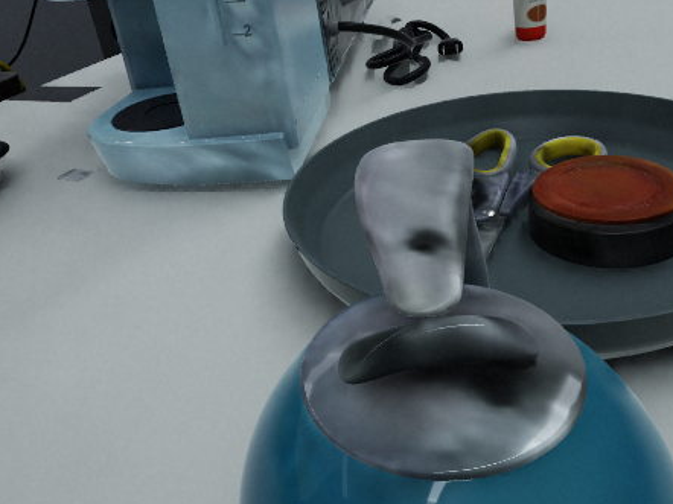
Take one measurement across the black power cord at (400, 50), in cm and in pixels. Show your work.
Actual size ≈ 5.0 cm
Opposite edges: (400, 29), (401, 85)
Size in pixels = √((401 - 400)² + (85 - 29)²) = 56 px
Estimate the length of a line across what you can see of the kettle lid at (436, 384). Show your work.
Actual size ≈ 6.8 cm
Opposite edges: (301, 395), (585, 373)
Size in pixels = √((585 - 301)² + (395 - 373)²) = 285 px
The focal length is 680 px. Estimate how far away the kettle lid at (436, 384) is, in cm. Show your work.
Distance = focal length · actual size / size in pixels = 680 · 6.8 / 285 = 16.2 cm
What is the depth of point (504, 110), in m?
0.46
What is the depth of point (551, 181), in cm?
35.0
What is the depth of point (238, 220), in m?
0.42
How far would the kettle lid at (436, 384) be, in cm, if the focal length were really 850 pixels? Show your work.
Distance = focal length · actual size / size in pixels = 850 · 6.8 / 285 = 20.3 cm
